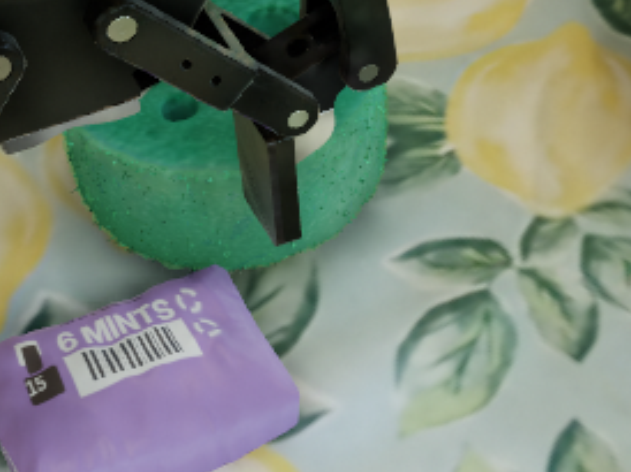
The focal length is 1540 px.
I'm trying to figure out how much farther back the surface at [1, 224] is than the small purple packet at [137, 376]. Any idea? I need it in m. 0.06 m
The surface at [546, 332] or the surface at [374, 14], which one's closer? The surface at [374, 14]
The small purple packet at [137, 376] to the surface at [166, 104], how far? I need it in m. 0.08 m
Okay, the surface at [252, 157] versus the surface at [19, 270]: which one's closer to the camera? The surface at [252, 157]
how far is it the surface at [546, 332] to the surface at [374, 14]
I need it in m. 0.12 m
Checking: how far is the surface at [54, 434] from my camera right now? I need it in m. 0.39 m
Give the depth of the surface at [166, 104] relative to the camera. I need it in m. 0.44 m
